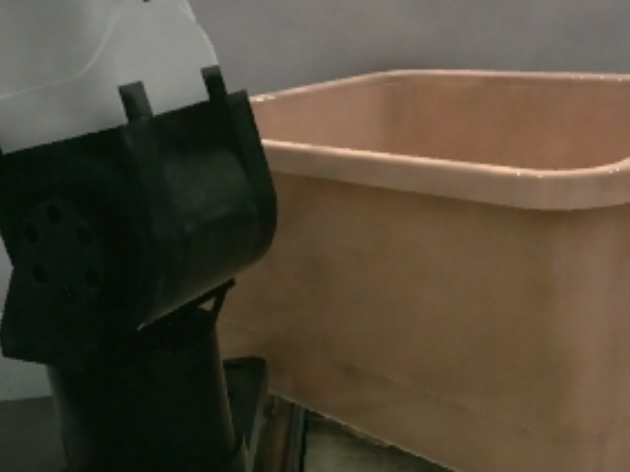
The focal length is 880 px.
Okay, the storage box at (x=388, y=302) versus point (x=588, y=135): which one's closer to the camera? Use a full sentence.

Of the storage box at (x=388, y=302) and point (x=588, y=135), the camera is closer to the storage box at (x=388, y=302).

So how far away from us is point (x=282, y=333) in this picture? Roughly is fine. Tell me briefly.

The camera sees point (x=282, y=333) at a depth of 42 cm.

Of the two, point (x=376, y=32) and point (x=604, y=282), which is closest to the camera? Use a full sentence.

Of point (x=376, y=32) and point (x=604, y=282), nearest the camera position is point (x=604, y=282).

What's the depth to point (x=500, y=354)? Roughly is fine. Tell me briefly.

Point (x=500, y=354) appears at a camera distance of 32 cm.

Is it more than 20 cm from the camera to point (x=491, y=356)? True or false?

True.

